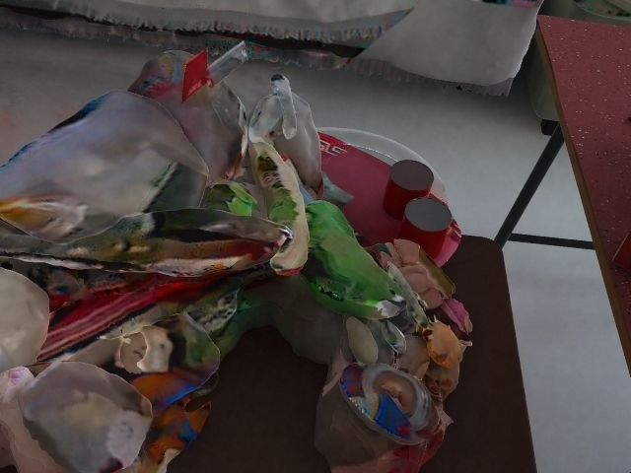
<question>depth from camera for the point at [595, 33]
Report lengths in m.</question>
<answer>1.103</answer>
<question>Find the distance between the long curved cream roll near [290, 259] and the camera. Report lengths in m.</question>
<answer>0.754</answer>
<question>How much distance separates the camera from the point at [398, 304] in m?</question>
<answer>0.789</answer>
